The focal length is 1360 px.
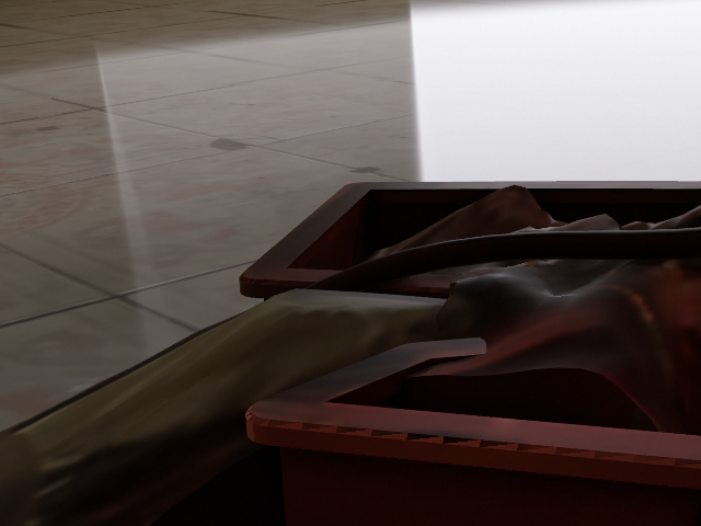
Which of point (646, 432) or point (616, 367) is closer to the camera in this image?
point (646, 432)

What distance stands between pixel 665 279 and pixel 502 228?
0.179 meters

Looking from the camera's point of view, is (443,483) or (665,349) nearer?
(443,483)

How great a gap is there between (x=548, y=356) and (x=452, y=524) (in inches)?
2.31

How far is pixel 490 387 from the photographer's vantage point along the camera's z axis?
0.392 m

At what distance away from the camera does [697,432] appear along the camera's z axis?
0.372m

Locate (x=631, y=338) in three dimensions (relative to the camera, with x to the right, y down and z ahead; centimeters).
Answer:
(8.3, 2.2, 40.1)

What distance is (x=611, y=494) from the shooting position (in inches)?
13.83

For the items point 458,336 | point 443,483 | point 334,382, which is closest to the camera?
point 443,483

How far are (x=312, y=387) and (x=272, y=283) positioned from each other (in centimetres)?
12.7

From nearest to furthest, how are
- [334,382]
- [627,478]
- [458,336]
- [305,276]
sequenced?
[627,478]
[334,382]
[458,336]
[305,276]

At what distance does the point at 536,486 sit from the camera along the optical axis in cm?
35.7

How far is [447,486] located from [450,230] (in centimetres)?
25.7

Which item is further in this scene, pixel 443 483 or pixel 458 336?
pixel 458 336

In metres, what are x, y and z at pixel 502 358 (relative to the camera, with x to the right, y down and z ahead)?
(0.045, 0.028, 0.401)

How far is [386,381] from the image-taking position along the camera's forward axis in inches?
15.69

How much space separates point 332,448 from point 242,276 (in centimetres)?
16.7

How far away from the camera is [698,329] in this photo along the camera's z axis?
405 mm

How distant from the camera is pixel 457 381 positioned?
396 millimetres

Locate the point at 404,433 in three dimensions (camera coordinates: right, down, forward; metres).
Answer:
(0.014, 0.045, 0.357)

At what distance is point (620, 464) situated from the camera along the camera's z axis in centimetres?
33.8

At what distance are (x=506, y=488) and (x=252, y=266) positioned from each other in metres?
0.198

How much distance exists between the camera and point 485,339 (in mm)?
422
